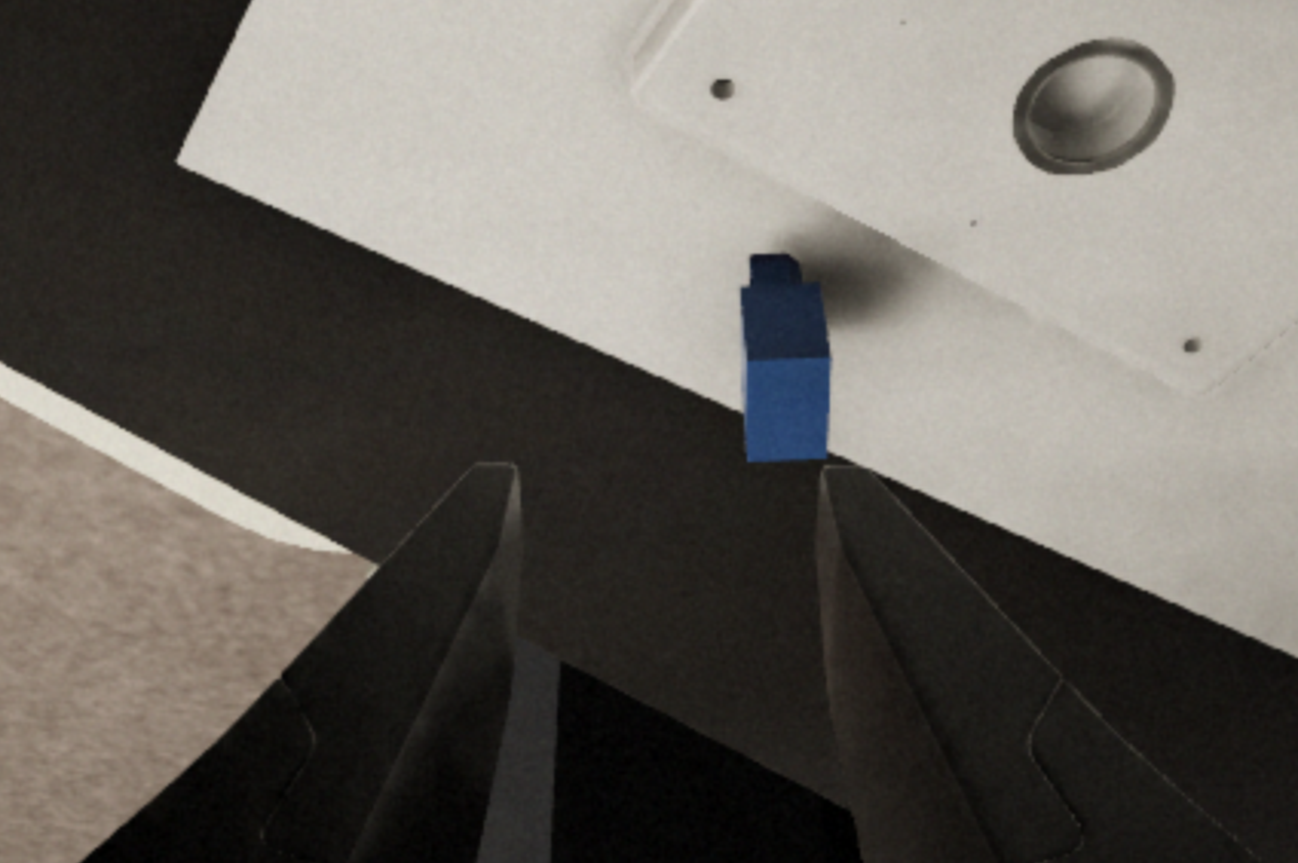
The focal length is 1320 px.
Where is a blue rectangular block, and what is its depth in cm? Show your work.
Pixel: (779, 335)
Edges: (786, 254), (786, 459)
Size in the image = 459 − 254 = 205 px
Physical size ≈ 3.2 cm
Depth = focal length × physical size ÷ size in the image = 1320 × 3.2 ÷ 205 = 20.6 cm
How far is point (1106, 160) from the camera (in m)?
0.186
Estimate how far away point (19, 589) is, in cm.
150.8
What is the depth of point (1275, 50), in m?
0.175
